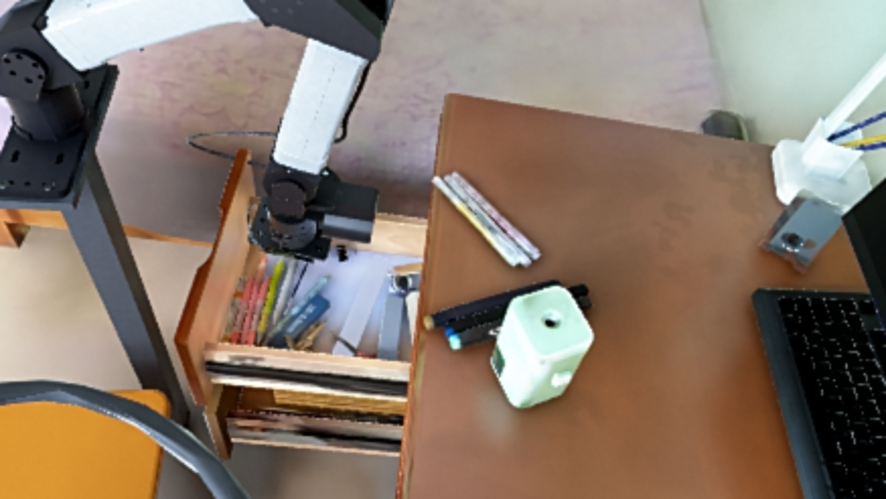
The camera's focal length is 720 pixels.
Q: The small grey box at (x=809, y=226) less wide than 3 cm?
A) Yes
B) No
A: B) No
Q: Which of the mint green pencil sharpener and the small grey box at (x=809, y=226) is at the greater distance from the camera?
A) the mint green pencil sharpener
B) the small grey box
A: B) the small grey box
